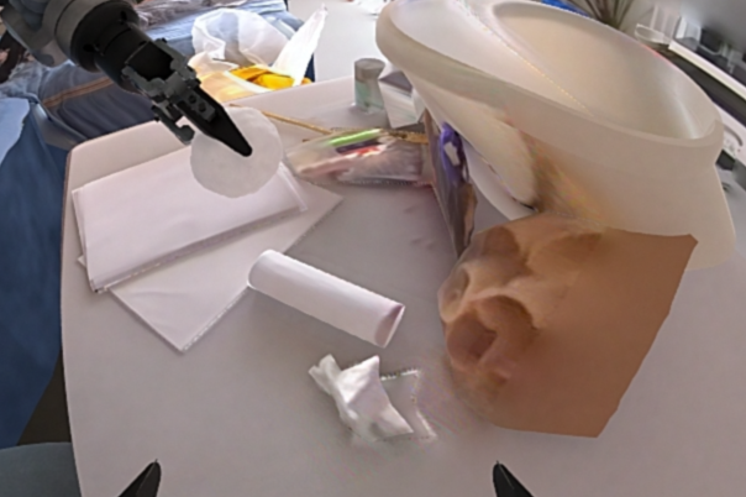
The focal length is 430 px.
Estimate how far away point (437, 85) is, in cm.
30.0
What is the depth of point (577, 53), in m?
0.48
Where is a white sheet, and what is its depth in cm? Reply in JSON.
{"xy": [190, 299], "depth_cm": 38.0}
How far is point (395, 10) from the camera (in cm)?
40.8
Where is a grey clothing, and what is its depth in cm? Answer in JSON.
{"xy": [171, 10], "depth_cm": 118.0}
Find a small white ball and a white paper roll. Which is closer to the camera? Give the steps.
Small white ball: at (262, 137), depth ≈ 28.5 cm
White paper roll: at (374, 315), depth ≈ 33.3 cm
Comparison: 28.5 < 33.3
Closer to the camera: small white ball
